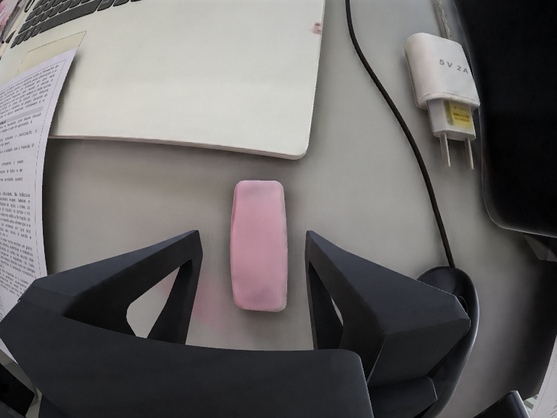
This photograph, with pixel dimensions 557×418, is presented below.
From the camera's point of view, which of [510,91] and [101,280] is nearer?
[101,280]

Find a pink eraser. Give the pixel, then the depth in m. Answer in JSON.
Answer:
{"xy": [257, 226], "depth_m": 0.111}

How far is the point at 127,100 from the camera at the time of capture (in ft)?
0.39

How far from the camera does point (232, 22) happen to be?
119 millimetres

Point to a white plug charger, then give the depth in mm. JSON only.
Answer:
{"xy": [450, 93], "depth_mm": 106}

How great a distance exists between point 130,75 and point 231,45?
6.4 cm

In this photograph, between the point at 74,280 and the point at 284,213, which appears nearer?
the point at 74,280

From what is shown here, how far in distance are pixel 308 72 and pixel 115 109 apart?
4.38 inches

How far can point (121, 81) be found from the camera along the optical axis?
11.9 cm

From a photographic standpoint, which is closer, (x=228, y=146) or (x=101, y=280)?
(x=101, y=280)

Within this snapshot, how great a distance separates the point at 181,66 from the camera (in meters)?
0.12

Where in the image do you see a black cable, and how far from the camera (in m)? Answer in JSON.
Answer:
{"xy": [405, 131], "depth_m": 0.128}

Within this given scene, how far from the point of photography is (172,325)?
8.2 centimetres

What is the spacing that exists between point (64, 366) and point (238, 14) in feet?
0.56

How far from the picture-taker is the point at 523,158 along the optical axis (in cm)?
8.5

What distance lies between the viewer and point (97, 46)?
0.12 m

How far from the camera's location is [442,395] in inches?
3.37

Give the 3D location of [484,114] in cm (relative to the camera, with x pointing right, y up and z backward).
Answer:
(13.5, 6.2, -11.7)

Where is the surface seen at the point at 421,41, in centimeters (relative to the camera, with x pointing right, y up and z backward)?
(8.6, 10.1, -11.1)

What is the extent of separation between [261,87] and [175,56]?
2.25 inches
